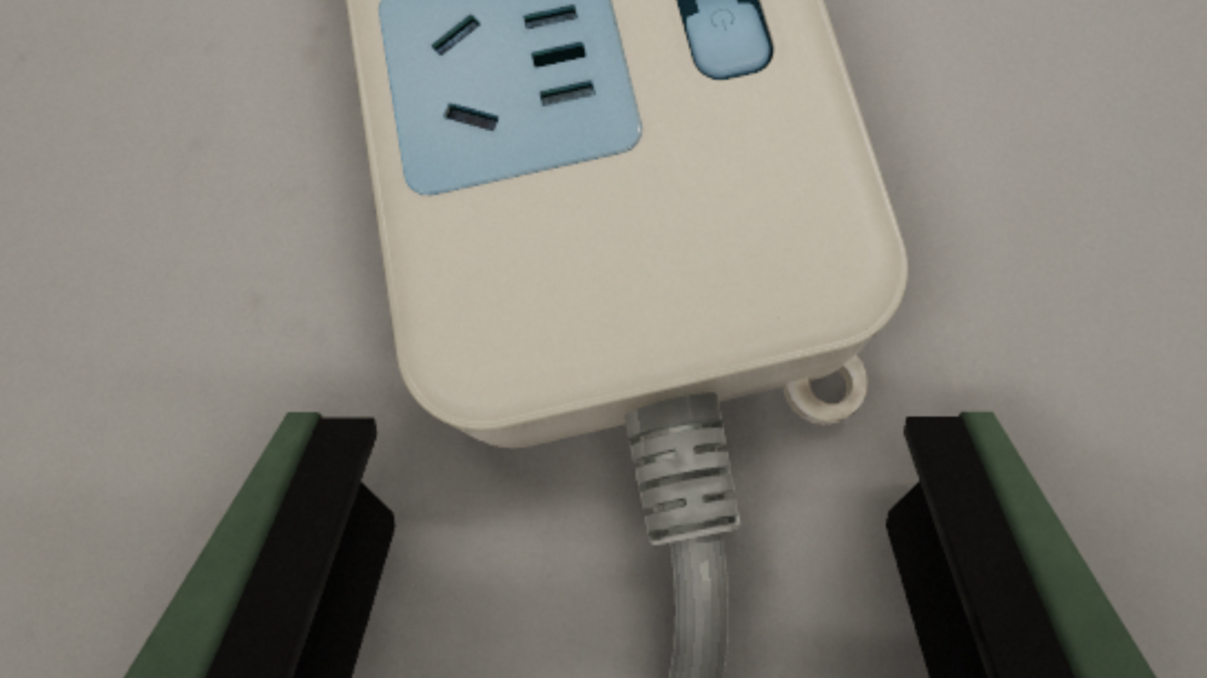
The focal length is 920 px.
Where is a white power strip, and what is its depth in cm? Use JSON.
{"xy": [681, 74], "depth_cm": 13.2}
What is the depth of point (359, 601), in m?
0.120
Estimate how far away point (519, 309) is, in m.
0.122
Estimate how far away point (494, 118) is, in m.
0.133
